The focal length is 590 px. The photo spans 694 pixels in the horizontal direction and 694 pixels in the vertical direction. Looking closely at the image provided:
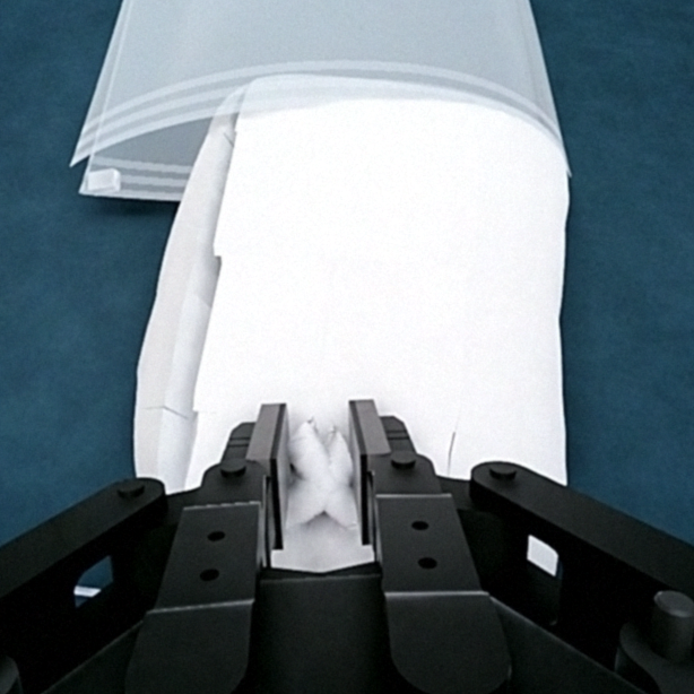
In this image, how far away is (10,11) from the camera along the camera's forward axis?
1.044ft

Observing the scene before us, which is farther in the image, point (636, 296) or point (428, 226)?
point (636, 296)

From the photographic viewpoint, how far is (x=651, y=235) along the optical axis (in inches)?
9.99

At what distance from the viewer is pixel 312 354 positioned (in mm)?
165

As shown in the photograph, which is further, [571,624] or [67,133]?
[67,133]

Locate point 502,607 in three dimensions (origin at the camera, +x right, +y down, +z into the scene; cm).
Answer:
(2.1, 3.5, 7.8)

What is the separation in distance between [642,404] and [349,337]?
122 millimetres

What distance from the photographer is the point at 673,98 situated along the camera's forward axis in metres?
0.29

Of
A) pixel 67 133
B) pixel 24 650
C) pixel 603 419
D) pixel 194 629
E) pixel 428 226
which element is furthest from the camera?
pixel 67 133

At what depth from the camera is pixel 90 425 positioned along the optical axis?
0.21 meters

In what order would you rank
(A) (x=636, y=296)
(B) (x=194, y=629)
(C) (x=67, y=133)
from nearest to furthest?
(B) (x=194, y=629) < (A) (x=636, y=296) < (C) (x=67, y=133)

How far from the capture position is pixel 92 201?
0.852 ft

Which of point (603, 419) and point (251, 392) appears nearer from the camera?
point (251, 392)

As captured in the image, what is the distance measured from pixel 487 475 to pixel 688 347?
15.9cm

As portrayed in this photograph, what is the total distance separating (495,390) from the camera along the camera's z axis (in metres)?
0.16

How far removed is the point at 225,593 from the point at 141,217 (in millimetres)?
215

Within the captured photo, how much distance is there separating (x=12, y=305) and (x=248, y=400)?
13.2cm

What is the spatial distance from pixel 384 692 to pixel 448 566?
0.72 inches

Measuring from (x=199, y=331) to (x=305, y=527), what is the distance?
0.07 metres

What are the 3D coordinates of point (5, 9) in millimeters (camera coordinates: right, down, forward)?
(-180, -178, 319)

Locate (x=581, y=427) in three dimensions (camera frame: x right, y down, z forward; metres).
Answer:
(0.084, 0.029, 0.214)

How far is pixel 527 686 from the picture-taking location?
0.213 ft

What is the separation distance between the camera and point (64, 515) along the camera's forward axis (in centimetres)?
10.1
